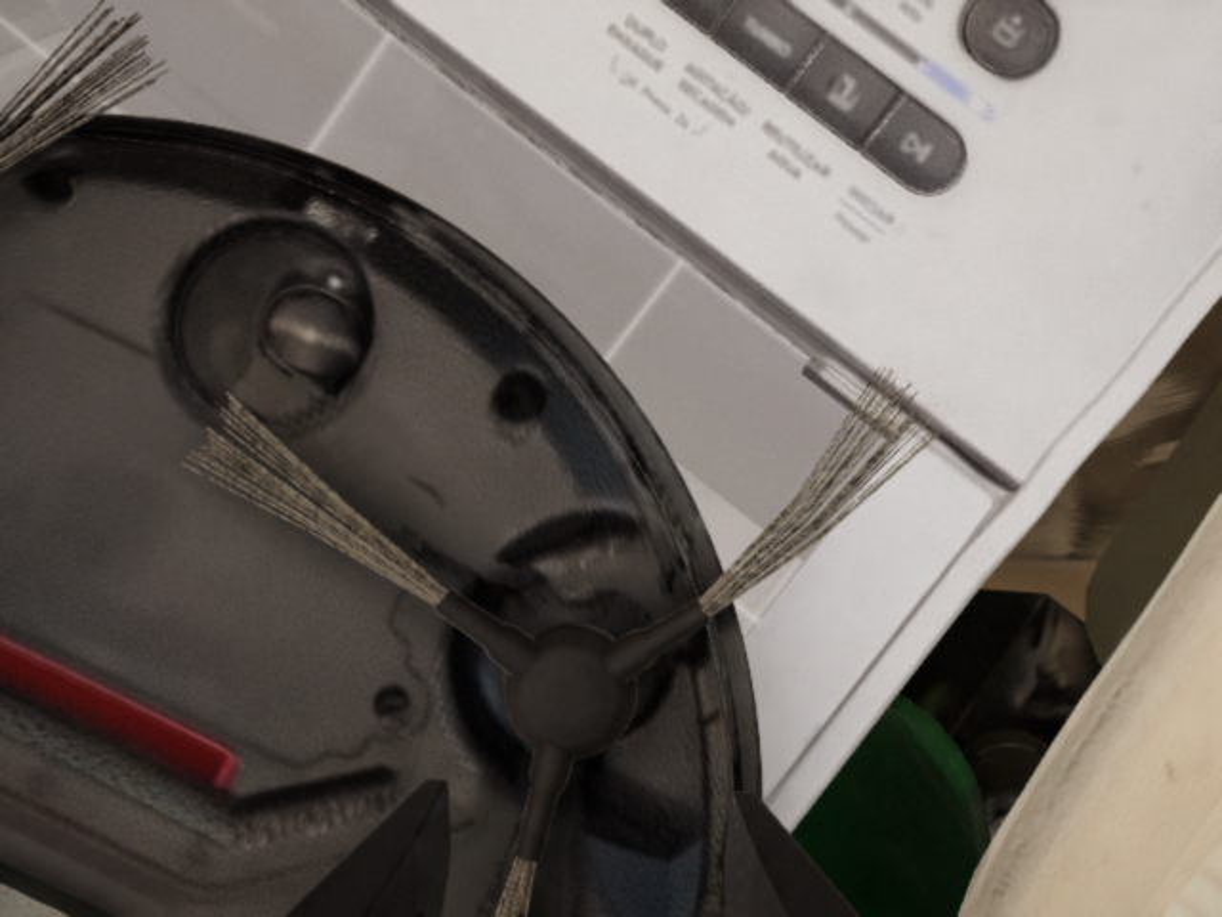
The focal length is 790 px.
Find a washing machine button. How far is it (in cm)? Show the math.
Location: (911, 128)
Endpoints: (882, 122), (958, 181)
Span in pixels = sqrt((958 - 882)^2 + (181 - 122)^2) = 96 px
Actual span: about 2.7 cm
Distance = focal length * actual span / span in pixels = 790 * 2.7 / 96 = 22.2 cm
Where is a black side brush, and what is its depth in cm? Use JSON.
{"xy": [554, 673], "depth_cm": 15.0}
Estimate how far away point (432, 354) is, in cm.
16.0
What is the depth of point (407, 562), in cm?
14.9
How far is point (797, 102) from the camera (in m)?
0.222
